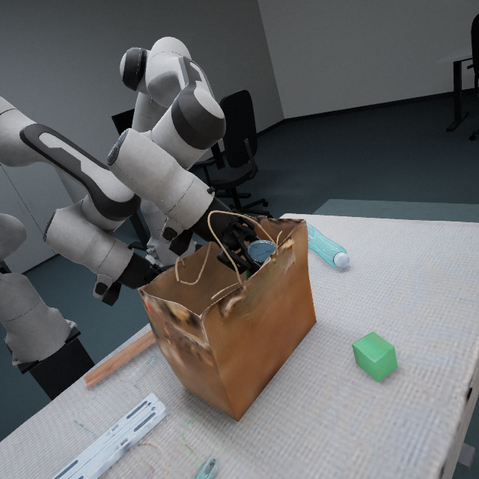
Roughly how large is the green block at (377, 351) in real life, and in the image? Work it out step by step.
Real size ≈ 7.0 cm
Edges: (362, 369), (387, 341)
Size in the image = √((387 - 362)² + (369 - 341)²) = 38 px
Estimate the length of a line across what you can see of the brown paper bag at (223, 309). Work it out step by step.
Real size ≈ 37.7 cm
Edges: (174, 373), (295, 218)
Size in the image = √((295 - 174)² + (373 - 218)²) = 197 px
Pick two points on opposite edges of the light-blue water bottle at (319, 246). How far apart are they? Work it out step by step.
Real size ≈ 5.2 cm
Edges: (315, 252), (327, 238)
Size in the image = √((327 - 315)² + (252 - 238)²) = 18 px
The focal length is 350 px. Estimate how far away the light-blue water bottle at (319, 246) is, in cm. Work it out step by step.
Depth = focal length × real size / size in the image = 350 × 5.2 / 18 = 101.1 cm
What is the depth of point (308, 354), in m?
0.703
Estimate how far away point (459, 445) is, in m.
0.532
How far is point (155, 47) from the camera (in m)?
0.783
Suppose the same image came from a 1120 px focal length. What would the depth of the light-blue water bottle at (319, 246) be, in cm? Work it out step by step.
Depth = focal length × real size / size in the image = 1120 × 5.2 / 18 = 323.6 cm
